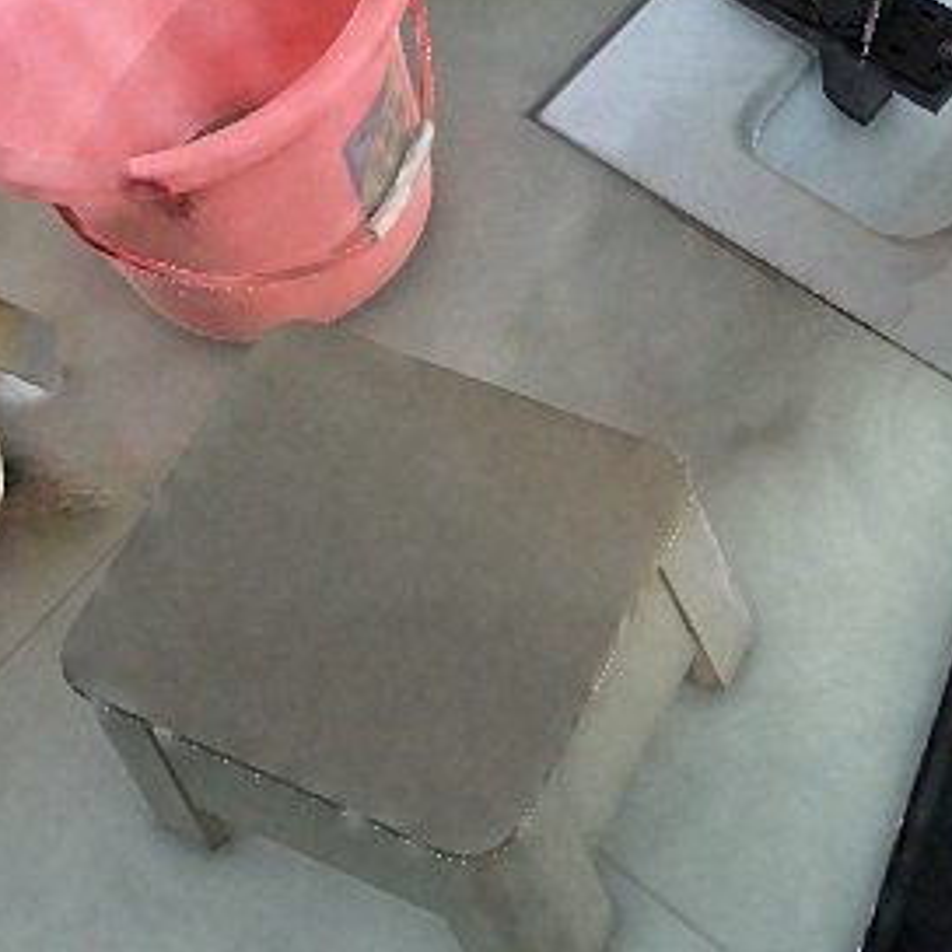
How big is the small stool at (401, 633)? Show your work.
Physical size ≈ 32.7 cm
Endpoints: (143, 515), (647, 746)
Size in the image = √((647 - 143)² + (746 - 515)²) = 554 px
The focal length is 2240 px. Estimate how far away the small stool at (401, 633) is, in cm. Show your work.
Distance = focal length × physical size / size in the image = 2240 × 32.7 / 554 = 132.2 cm
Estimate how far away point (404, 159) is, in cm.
158.4
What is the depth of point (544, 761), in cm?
121.2
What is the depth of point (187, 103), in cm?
173.0
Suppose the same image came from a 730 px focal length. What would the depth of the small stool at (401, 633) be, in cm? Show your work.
Distance = focal length × physical size / size in the image = 730 × 32.7 / 554 = 43.1 cm
